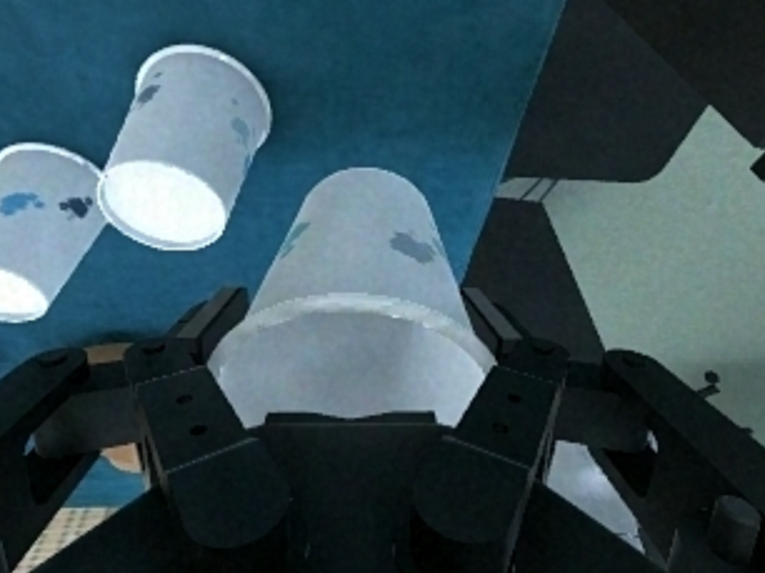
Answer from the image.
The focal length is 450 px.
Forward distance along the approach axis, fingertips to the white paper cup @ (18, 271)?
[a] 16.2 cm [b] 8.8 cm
b
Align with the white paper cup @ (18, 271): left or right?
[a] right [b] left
b
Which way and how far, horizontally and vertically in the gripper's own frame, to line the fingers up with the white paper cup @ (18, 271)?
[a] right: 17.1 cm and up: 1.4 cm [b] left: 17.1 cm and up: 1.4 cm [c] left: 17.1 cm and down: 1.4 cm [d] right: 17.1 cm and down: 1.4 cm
c
